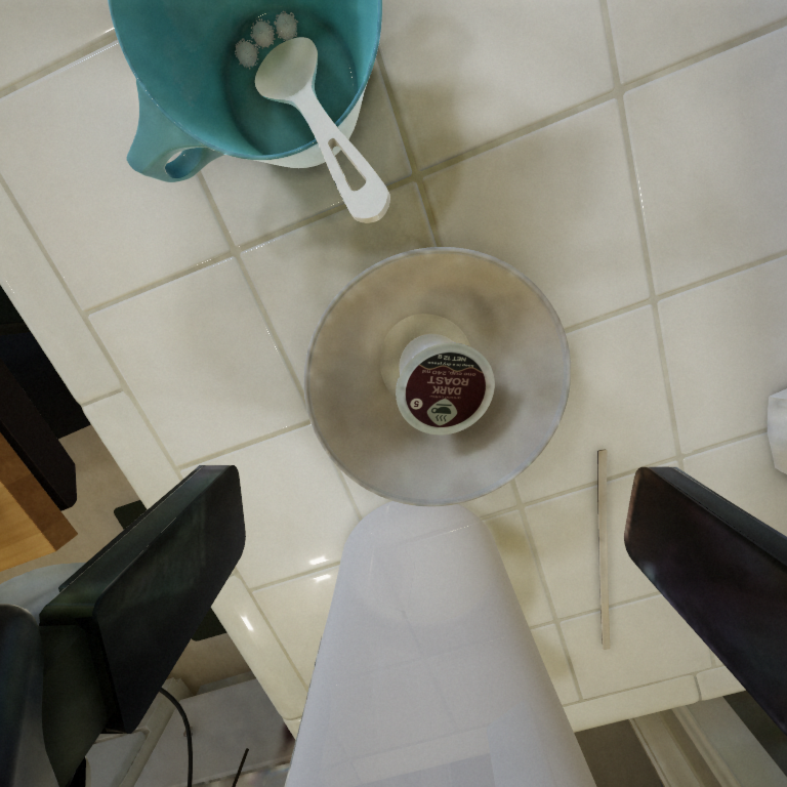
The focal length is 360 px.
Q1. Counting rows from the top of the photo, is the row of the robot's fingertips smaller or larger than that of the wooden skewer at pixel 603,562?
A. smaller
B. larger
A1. A. smaller

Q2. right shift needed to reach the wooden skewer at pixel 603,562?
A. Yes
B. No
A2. A. Yes

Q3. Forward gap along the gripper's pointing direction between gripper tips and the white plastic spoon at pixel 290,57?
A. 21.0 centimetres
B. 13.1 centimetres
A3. B. 13.1 centimetres

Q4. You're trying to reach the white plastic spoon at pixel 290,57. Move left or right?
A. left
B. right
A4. A. left

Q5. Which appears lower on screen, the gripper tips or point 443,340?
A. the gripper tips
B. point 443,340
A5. A. the gripper tips

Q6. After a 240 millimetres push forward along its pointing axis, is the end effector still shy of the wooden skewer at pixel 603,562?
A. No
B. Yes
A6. A. No

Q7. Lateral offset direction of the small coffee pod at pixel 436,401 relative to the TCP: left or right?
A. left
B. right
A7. B. right

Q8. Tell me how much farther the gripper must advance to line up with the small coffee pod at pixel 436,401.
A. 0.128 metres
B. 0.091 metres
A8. B. 0.091 metres

